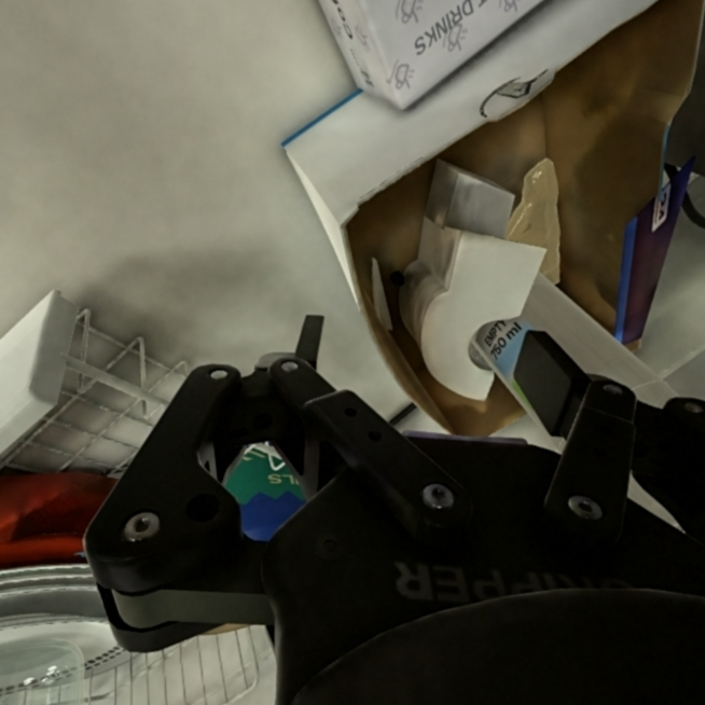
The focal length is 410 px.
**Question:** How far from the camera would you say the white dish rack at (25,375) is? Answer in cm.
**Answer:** 20.6 cm

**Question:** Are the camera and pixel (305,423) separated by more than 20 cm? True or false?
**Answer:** False

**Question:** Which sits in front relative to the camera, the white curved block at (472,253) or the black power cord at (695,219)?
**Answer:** The white curved block

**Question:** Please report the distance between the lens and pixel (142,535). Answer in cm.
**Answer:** 6.5 cm

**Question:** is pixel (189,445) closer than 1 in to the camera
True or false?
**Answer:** False

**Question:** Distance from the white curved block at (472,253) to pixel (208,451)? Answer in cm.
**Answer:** 24.3 cm

